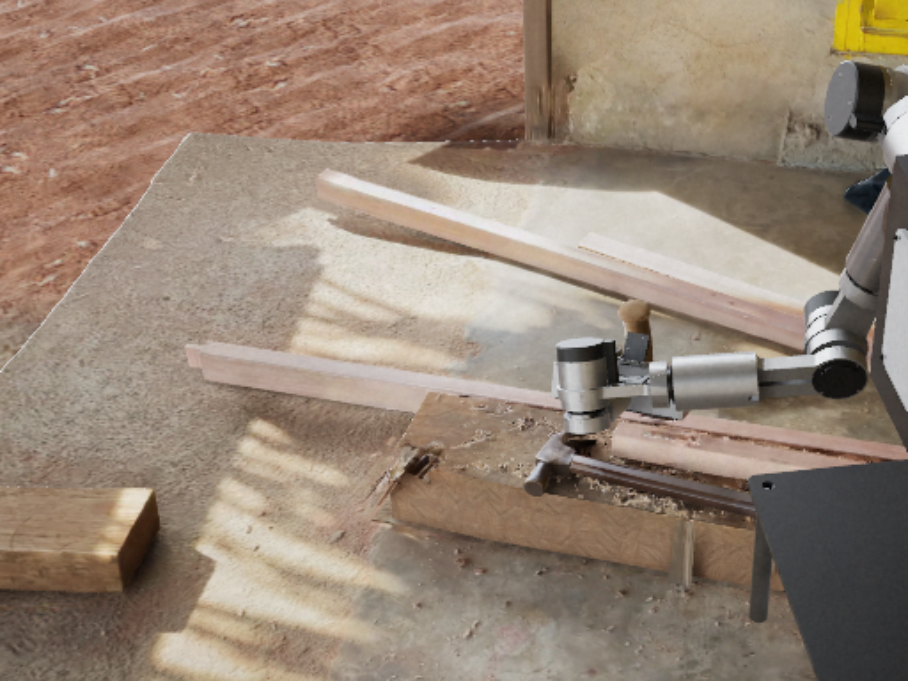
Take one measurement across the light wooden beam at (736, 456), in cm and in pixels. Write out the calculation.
Real size: about 4.5 cm
Endpoints: (733, 476), (740, 440)
Size in pixels = sqrt((740 - 733)^2 + (476 - 440)^2) = 37 px
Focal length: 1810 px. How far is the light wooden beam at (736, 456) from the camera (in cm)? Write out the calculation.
Depth = focal length * real size / size in pixels = 1810 * 4.5 / 37 = 220.1 cm
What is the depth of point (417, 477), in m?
2.255
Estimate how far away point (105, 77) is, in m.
3.589
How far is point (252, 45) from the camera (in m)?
3.670
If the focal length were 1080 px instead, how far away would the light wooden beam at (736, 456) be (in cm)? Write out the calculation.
Depth = focal length * real size / size in pixels = 1080 * 4.5 / 37 = 131.4 cm
